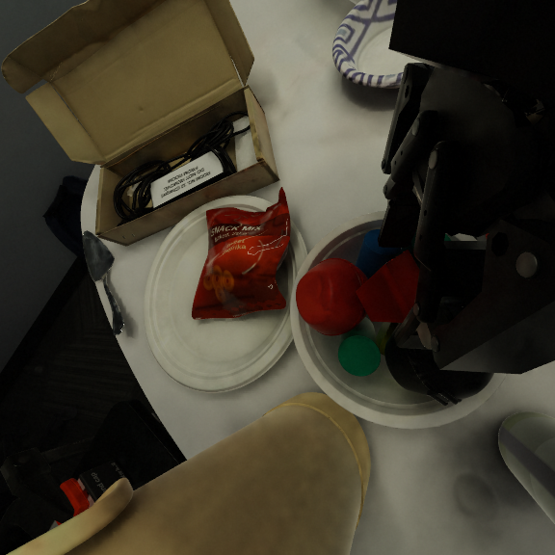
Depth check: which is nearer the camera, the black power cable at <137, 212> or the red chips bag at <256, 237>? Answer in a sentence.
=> The red chips bag is closest.
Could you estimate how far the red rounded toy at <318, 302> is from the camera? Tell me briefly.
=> Roughly 18.8 cm.
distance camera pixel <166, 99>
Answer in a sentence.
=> Its depth is about 35.3 cm.
